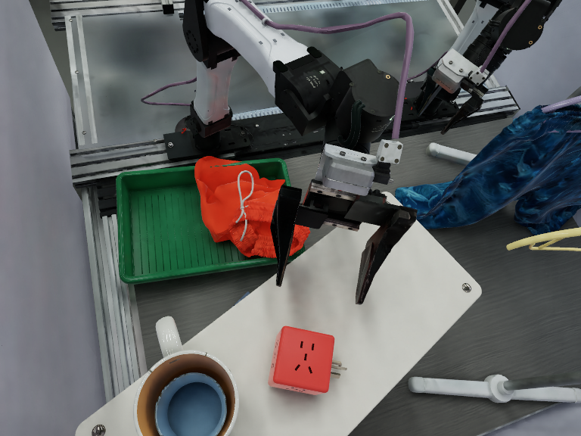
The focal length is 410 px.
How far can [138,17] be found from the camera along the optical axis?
1165mm

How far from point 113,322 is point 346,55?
95.1cm

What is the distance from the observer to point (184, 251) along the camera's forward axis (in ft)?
2.94

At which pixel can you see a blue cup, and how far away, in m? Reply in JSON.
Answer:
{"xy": [200, 393], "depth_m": 0.459}

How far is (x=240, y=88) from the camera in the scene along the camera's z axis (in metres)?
1.11

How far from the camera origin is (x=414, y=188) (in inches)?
41.29

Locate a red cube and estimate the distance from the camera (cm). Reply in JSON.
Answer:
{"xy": [299, 367], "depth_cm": 44.1}

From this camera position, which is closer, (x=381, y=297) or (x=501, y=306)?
(x=381, y=297)

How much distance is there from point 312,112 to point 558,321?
2.784 ft

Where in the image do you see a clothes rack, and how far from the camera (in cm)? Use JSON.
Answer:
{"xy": [492, 389], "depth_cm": 84.9}

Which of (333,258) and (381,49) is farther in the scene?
(381,49)

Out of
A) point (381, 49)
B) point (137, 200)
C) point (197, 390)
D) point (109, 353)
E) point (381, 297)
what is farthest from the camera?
point (381, 49)

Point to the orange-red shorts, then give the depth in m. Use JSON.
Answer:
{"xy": [228, 192], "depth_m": 0.917}

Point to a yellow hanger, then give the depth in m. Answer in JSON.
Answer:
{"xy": [531, 241], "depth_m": 0.569}

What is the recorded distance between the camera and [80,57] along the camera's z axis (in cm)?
107.7

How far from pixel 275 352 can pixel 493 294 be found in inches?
27.73

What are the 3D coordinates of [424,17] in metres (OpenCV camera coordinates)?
(0.440, -0.659, 1.358)

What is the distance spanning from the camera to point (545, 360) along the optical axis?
921 mm

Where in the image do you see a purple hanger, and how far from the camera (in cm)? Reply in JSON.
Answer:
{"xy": [567, 103], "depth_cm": 66.1}

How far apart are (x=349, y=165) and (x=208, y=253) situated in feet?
1.97

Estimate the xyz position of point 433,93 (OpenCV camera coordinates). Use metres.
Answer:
(0.250, -0.217, 0.723)

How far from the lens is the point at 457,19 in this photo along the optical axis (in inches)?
54.27

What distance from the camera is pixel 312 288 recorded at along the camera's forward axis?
1.782ft
